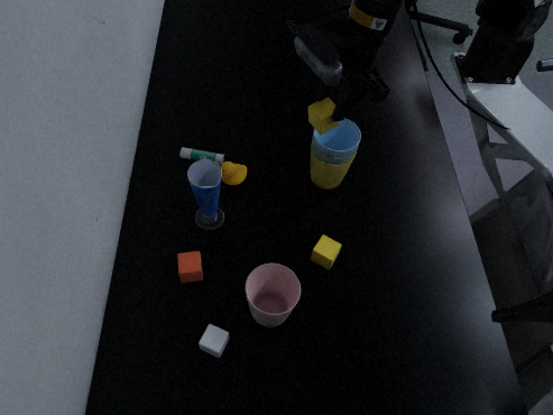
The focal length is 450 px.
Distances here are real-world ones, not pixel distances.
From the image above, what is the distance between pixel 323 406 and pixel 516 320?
0.269m

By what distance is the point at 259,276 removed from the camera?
0.652 meters

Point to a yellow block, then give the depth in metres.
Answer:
(322, 114), 0.673 metres

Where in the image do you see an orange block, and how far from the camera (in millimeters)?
[194, 268], 677 millimeters

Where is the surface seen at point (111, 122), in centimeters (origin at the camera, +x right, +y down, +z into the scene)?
(-26.1, -13.4, 69.7)

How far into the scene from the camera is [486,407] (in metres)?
0.633

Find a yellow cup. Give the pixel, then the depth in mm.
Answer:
(321, 174), 778 mm

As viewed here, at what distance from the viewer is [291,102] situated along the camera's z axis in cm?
94.0

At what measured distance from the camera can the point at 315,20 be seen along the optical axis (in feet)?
3.611

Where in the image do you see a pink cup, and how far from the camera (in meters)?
(279, 291), 0.685 meters

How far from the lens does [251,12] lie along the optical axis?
1.105m

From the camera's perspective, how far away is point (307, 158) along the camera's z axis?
858 millimetres

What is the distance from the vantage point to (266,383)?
2.056 feet

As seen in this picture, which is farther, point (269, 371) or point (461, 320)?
point (461, 320)

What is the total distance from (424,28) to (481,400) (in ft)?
6.558

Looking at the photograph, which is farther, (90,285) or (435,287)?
(435,287)

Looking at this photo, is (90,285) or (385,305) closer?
(90,285)

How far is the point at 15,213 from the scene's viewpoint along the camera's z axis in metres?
0.401

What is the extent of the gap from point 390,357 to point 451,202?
311 mm

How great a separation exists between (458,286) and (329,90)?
366 mm

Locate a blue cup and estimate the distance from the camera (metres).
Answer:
(208, 176), 0.709 metres

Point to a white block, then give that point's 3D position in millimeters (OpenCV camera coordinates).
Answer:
(212, 343), at (-90, 191, 623)

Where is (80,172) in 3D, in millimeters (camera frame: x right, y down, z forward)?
(-253, -46, 564)
